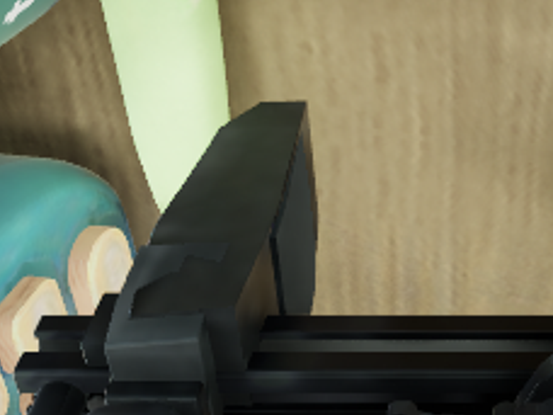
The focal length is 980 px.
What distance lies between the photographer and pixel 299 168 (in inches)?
5.77

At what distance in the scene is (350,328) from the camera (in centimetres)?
12.6

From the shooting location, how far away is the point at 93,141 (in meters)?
0.244

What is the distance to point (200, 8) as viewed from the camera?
0.643 ft

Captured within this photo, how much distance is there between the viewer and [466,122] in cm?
20.5

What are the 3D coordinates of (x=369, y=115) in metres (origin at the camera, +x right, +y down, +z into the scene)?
(0.020, -0.020, 0.212)

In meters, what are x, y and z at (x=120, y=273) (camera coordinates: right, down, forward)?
(-0.035, 0.015, 0.243)

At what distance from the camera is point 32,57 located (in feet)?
0.770

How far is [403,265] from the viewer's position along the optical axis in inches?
9.26

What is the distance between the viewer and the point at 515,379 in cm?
11.7

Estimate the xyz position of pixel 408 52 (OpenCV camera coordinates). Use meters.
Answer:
(0.027, -0.032, 0.199)

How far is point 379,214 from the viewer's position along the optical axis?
0.749 ft

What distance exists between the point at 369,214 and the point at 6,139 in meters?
0.091

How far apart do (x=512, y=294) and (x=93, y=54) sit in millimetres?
110
